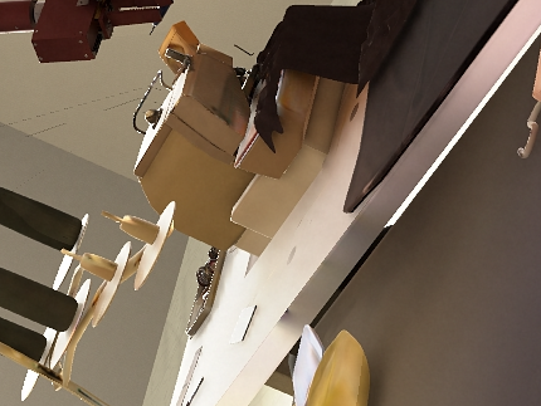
Find the depth of the dark green thread cone at <27, 224>. Answer in a sentence.
Answer: From the lens, the dark green thread cone at <27, 224> is about 330 centimetres away.
Camera-to-surface at <331, 127> range? Answer in a sentence.
Answer: The camera sees the surface at <331, 127> at a depth of 308 centimetres.
In this photo, does the white pointed scrap at <308, 343> lie less than 200 centimetres from the point the shot was taken from? (yes/no)
Answer: No.
